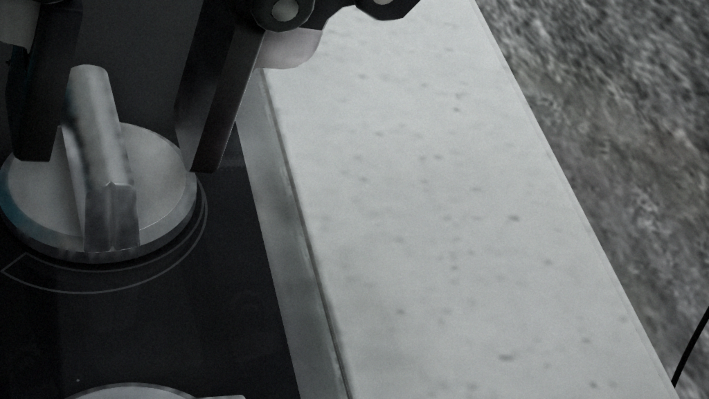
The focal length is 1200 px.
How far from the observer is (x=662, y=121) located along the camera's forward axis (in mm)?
1798

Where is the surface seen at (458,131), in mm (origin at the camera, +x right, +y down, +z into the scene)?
(26, -17, 299)

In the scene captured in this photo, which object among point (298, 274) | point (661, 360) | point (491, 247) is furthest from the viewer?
point (661, 360)

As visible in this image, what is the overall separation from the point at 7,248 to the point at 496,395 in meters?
0.103

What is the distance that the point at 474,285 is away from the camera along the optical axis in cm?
26.0

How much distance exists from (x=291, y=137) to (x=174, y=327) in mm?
70

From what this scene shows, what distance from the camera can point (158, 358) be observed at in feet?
0.750

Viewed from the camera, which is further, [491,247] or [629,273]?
[629,273]

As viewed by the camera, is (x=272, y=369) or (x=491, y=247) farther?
(x=491, y=247)

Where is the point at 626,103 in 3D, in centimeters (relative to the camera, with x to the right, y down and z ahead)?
(41.2, -14.5, 182.0)

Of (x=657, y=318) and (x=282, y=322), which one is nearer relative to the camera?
(x=282, y=322)

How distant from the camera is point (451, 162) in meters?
0.290

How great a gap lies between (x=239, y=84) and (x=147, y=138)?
41mm

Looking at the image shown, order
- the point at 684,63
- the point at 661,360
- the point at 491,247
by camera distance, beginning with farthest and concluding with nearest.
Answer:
the point at 684,63, the point at 661,360, the point at 491,247

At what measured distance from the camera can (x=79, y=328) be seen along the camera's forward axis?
0.760ft

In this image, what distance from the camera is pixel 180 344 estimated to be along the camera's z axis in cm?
23.2

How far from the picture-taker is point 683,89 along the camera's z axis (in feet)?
6.126

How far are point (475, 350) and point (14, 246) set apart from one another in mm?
97

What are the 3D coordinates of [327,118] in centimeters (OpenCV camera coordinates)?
(-0.7, -2.0, 29.6)

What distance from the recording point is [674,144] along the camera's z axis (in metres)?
1.760

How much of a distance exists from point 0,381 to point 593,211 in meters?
1.460

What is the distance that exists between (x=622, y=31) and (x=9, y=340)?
1834mm

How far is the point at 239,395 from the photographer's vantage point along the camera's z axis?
0.199 meters
